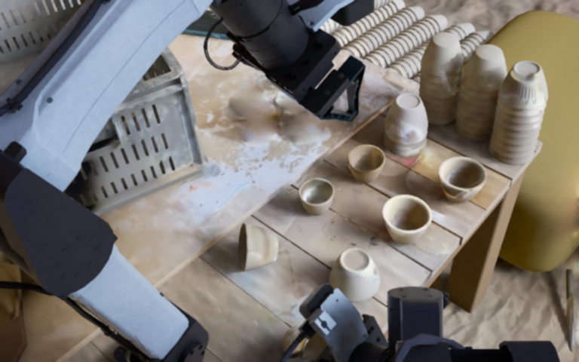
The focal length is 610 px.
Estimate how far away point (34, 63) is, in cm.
41.0
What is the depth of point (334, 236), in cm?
90.2
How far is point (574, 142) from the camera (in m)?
1.280
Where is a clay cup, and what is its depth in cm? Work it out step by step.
Location: (350, 274)
Edge pixels: (337, 259), (376, 291)
Span in the image = √((376 - 337)² + (291 - 259)²) = 50 px
Actual span ≈ 7.2 cm
Distance = focal length · actual span / span in the image = 610 · 7.2 / 50 = 87.8 cm
